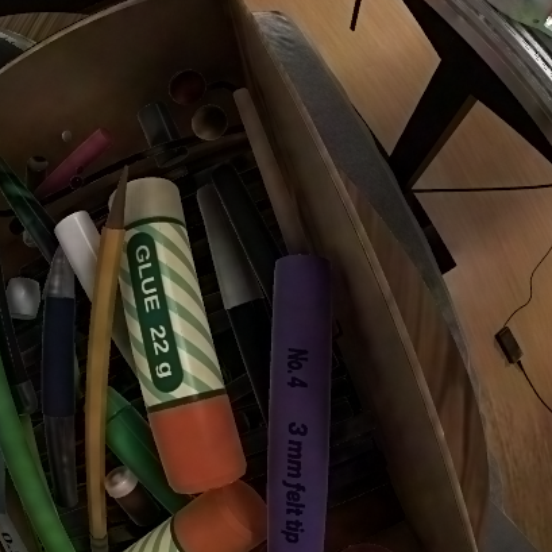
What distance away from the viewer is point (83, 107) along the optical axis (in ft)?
0.470

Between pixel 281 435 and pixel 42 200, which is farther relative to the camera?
pixel 42 200

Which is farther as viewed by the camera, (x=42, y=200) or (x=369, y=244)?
(x=42, y=200)

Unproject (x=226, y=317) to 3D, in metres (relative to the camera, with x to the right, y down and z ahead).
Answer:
(-0.021, 0.017, 0.161)

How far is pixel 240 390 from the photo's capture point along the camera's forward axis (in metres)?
0.154

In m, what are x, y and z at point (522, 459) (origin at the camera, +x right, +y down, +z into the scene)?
(0.807, 0.587, 1.011)

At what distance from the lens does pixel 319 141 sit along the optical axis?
0.091 metres

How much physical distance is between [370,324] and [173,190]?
80mm

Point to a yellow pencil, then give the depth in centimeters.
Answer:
(95, 379), 11.6 centimeters

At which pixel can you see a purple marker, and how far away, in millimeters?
(304,444), 100 millimeters

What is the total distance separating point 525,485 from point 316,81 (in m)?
1.353

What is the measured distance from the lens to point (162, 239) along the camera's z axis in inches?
4.78

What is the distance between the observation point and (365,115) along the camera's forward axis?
1251 mm

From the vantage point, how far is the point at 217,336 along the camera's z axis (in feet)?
0.596

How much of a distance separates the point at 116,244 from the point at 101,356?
3.6 centimetres

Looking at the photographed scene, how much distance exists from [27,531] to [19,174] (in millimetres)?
183

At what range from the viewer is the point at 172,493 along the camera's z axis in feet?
0.394

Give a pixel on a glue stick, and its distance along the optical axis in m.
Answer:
(158, 266), 0.118 m

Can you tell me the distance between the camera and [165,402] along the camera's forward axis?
0.106 metres

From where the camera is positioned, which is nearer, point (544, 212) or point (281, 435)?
point (281, 435)
